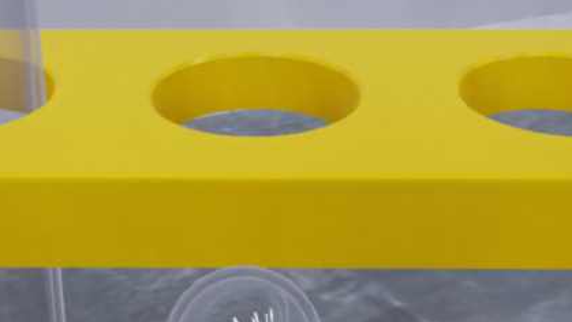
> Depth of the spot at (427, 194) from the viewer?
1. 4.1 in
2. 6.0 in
1. 4.1 in
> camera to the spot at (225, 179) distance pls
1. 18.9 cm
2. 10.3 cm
2. 10.3 cm
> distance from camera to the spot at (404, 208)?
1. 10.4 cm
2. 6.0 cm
1. 10.4 cm
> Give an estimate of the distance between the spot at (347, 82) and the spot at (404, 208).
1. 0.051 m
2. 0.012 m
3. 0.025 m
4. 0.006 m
3. 0.025 m
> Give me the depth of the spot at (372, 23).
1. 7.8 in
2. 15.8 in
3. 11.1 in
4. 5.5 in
2. 15.8 in
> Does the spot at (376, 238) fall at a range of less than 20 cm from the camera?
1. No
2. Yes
2. Yes
